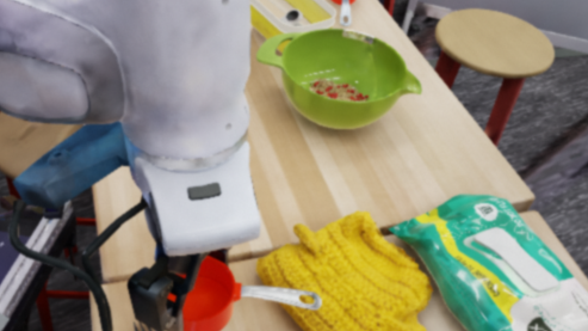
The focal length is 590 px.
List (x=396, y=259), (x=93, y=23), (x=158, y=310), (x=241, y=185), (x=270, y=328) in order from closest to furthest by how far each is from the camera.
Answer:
1. (x=93, y=23)
2. (x=241, y=185)
3. (x=158, y=310)
4. (x=270, y=328)
5. (x=396, y=259)

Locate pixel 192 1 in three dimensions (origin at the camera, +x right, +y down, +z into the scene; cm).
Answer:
(-5.3, -8.5, 30.5)

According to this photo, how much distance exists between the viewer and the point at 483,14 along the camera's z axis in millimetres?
1850

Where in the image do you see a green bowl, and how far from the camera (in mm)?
(327, 56), 966 mm

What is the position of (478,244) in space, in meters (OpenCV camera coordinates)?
(0.218, 0.093, 0.707)

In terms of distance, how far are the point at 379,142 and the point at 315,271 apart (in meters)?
0.299

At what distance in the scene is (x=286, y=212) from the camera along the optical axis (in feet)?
2.549

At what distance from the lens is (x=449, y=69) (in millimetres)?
1757

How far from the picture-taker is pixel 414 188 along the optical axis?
2.736 feet

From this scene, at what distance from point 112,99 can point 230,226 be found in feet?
0.344

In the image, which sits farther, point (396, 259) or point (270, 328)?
point (396, 259)

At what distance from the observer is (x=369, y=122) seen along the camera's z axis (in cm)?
86.2

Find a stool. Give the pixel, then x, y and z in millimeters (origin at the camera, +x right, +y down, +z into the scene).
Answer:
[497,31], at (608, -399, 1787)

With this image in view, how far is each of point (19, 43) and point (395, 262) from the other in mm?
511

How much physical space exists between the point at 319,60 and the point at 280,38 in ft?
0.276

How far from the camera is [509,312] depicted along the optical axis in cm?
64.3

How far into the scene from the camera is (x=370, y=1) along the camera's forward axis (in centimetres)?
119.4

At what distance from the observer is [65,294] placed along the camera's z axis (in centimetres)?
152.6

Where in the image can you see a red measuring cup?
[210, 284]
